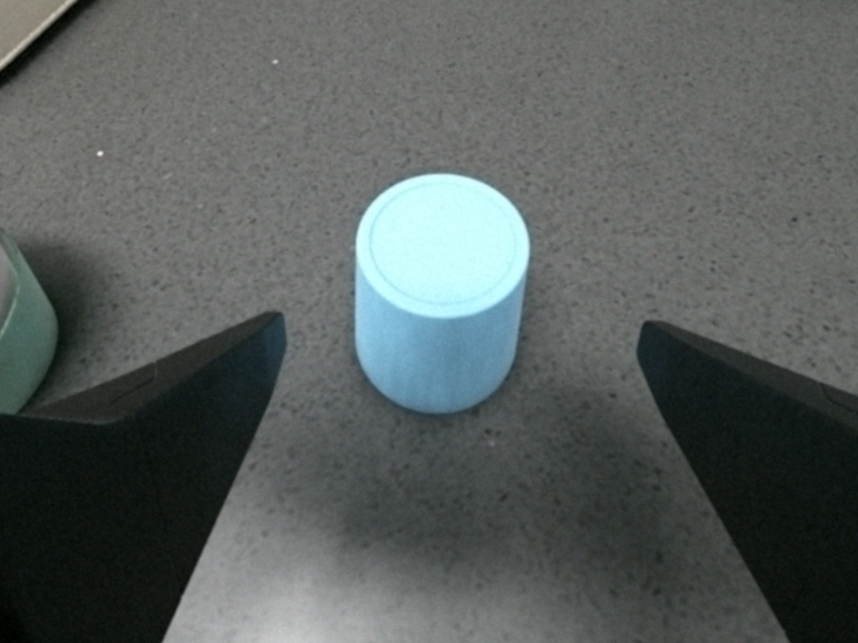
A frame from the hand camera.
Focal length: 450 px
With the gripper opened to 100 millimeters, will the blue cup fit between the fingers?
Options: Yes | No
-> Yes
